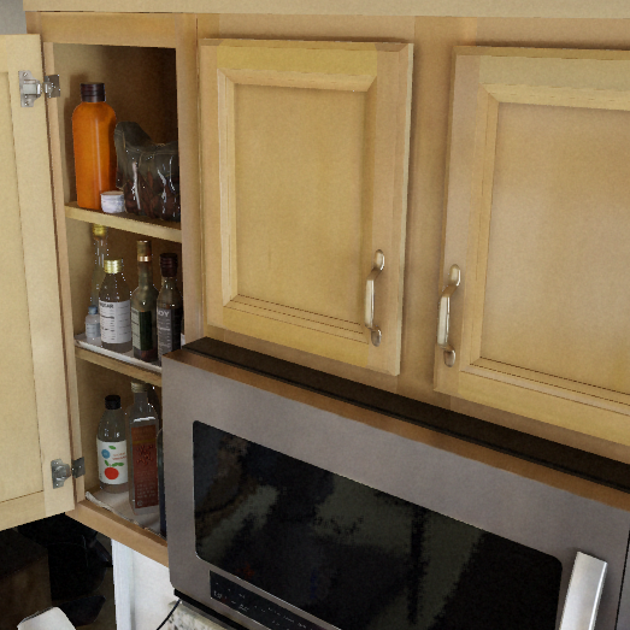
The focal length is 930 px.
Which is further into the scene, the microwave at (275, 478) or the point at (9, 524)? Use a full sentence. Between the point at (9, 524) and the microwave at (275, 478), the one that lies farther from the camera is the point at (9, 524).
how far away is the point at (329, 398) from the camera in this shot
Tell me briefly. The point at (329, 398) is at a depth of 1.20 meters.
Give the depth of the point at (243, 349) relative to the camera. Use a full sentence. The z-distance from the camera to the point at (243, 349) is 1.36 meters.
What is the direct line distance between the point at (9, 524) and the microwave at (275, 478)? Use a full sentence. The distance separating the point at (9, 524) and the microwave at (275, 478) is roughly 0.67 meters.
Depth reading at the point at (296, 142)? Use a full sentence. The z-distance from the camera to the point at (296, 142) is 1.20 meters.
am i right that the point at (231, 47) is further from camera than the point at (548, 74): Yep.
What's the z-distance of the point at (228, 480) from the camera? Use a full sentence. In camera coordinates, the point at (228, 480) has a depth of 1.31 meters.
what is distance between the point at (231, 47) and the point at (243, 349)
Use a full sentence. The distance separating the point at (231, 47) and the point at (243, 349) is roughly 0.43 meters.
